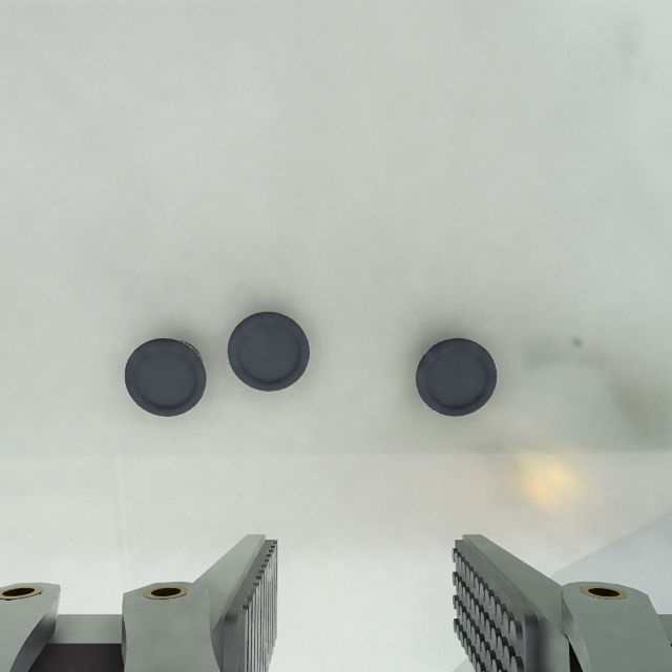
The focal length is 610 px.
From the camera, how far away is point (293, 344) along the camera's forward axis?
7.21 inches

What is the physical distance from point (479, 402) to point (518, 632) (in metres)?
0.10

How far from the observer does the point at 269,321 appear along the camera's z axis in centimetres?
18.1

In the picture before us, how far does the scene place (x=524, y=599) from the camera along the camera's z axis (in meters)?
0.10

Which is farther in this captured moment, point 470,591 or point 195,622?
point 470,591

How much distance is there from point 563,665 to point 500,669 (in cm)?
2.5

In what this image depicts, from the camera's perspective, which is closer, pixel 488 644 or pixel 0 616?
pixel 0 616

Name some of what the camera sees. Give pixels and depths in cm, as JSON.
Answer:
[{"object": "black knob", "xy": [440, 379], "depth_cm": 18.6}]

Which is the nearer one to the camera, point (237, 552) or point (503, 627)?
point (503, 627)

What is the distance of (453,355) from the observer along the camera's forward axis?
18.4cm

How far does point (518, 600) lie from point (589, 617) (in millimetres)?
26

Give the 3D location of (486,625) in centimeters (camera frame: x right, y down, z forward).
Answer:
(2.7, 5.2, 10.9)

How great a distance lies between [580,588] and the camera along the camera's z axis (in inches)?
3.36

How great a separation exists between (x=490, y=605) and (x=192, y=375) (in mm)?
111

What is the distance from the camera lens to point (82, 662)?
0.08m

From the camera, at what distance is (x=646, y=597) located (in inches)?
3.19

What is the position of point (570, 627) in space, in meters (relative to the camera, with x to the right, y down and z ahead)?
(0.029, 0.036, 0.076)

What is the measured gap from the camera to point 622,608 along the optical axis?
0.252 feet
